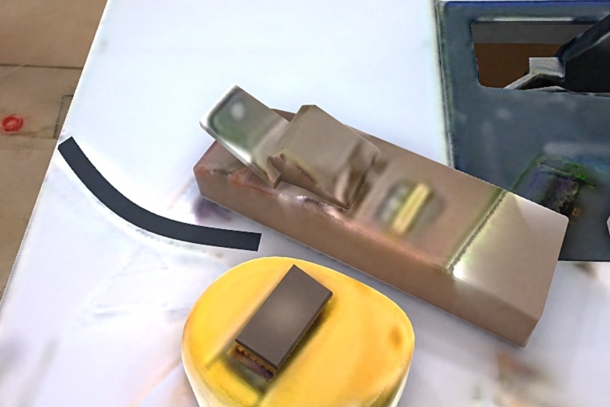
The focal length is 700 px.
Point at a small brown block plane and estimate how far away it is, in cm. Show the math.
Location: (441, 234)
Endpoints: (199, 119), (550, 285)
Apparent size = √((550 - 199)² + (285 - 119)²) = 388 px
Physical size ≈ 12.5 cm
Distance = focal length · physical size / apparent size = 700 · 12.5 / 388 = 22.6 cm
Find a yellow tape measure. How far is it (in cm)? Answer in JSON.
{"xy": [251, 358], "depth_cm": 20.2}
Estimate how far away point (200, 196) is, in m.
0.28
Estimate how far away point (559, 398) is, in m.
0.22
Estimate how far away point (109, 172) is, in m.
0.29
